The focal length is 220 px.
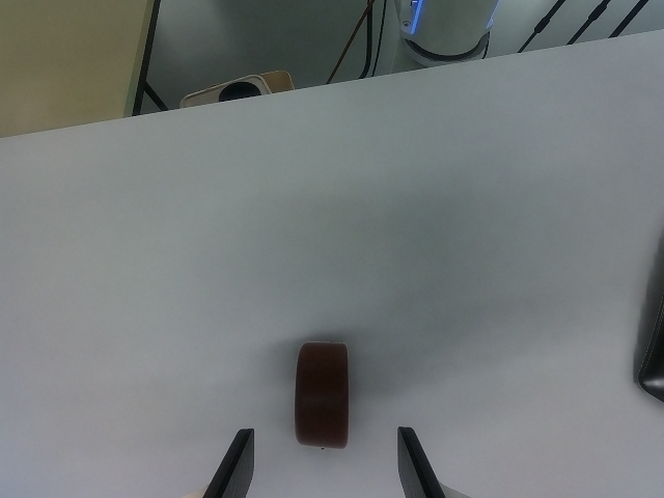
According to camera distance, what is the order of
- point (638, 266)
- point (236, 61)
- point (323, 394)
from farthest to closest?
1. point (236, 61)
2. point (638, 266)
3. point (323, 394)

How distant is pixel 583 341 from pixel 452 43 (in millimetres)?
525

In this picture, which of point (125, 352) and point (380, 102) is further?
point (380, 102)

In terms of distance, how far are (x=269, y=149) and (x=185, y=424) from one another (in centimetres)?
24.6

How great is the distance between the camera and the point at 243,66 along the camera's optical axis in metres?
1.32

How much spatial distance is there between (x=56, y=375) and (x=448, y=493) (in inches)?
10.73

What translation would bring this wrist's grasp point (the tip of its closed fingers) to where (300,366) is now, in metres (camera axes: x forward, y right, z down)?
(0.034, -0.017, -0.015)

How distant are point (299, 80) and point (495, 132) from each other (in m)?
1.40

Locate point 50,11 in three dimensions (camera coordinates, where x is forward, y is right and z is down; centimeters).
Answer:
(39.3, -49.7, -41.9)

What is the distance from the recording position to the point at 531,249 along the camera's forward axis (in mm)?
200

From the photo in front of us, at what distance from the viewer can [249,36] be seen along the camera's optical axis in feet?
4.59

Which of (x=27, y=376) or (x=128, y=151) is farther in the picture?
(x=128, y=151)

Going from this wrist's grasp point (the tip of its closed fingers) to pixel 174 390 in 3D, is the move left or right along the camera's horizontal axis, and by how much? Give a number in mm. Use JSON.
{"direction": "left", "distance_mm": 117}

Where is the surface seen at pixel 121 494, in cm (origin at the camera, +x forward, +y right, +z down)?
(15.2, -14.3, 16.8)

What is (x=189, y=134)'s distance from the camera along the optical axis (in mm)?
239

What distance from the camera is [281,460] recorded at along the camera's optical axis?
15.7 cm

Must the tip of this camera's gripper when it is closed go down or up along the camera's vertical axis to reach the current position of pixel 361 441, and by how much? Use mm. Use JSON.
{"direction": "down", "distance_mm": 48}

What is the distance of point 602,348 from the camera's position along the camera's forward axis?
0.577 ft

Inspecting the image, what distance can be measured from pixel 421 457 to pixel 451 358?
0.11m

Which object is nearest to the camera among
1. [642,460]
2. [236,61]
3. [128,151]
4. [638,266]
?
[642,460]

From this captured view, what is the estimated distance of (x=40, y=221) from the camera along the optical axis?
0.21m

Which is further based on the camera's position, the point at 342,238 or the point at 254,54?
the point at 254,54

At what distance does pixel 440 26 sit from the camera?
0.41 meters

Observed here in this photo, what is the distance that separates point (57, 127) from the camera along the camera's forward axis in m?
0.32

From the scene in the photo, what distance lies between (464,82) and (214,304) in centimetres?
35.5

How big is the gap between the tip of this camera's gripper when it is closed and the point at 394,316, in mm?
100

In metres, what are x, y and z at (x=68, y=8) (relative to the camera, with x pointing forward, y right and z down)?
(0.395, -0.467, -0.426)
